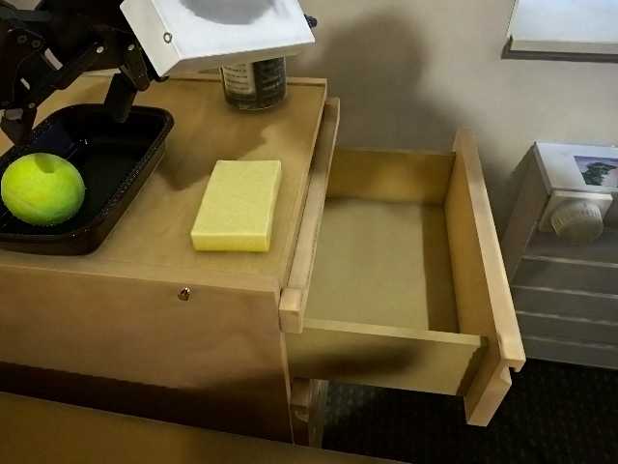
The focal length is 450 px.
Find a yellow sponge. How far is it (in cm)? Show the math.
Position in the image: (240, 192)
Edge pixels: (202, 199), (274, 211)
Apparent size = √((274 − 202)² + (211 − 199)²) = 73 px
Physical size ≈ 6.8 cm
Depth = focal length × physical size ÷ apparent size = 450 × 6.8 ÷ 73 = 41.9 cm
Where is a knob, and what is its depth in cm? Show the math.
Position in the image: (576, 220)
Edge pixels: (570, 201), (584, 243)
Apparent size = √((584 − 570)² + (243 − 201)²) = 44 px
Physical size ≈ 6.6 cm
Depth = focal length × physical size ÷ apparent size = 450 × 6.6 ÷ 44 = 67.5 cm
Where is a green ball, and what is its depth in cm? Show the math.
Position in the image: (36, 179)
Edge pixels: (29, 224), (55, 155)
Apparent size = √((55 − 29)² + (224 − 155)²) = 74 px
Physical size ≈ 6.6 cm
Depth = focal length × physical size ÷ apparent size = 450 × 6.6 ÷ 74 = 40.1 cm
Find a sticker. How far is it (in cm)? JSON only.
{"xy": [603, 173], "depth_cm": 66.9}
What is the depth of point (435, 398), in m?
1.059
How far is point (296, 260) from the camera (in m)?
0.444
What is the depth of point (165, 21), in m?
0.200
